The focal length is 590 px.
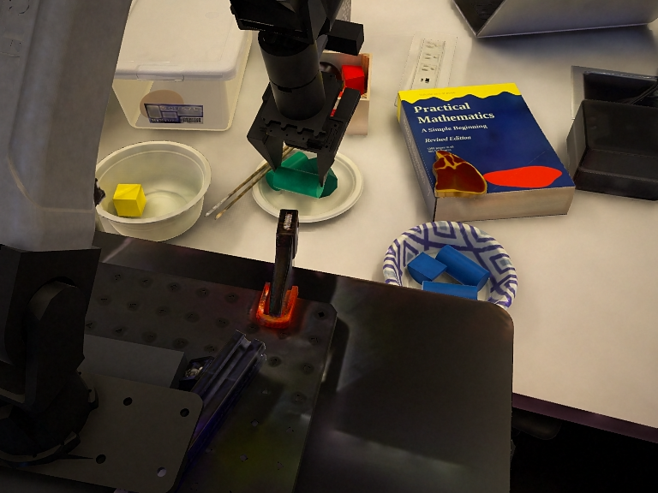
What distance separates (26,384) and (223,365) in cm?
13.8

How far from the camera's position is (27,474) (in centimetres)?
37.4

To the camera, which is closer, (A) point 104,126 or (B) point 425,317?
(B) point 425,317

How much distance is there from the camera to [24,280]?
29.2 centimetres

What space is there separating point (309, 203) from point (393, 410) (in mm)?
403

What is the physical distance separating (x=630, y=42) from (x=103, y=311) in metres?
1.041

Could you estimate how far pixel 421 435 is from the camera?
42.7 centimetres

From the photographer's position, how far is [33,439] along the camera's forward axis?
0.353 metres

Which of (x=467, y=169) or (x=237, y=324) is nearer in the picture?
(x=237, y=324)

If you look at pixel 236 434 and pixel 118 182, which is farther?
pixel 118 182

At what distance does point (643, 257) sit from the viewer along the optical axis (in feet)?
2.413

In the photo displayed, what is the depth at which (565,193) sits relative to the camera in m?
0.761

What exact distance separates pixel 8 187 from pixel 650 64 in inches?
42.26

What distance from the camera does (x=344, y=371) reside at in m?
0.461

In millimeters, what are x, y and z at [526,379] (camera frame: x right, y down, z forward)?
(206, 139, 620)

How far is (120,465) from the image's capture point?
36.8cm

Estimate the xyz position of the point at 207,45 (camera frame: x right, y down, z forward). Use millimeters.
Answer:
(-171, -283, 839)
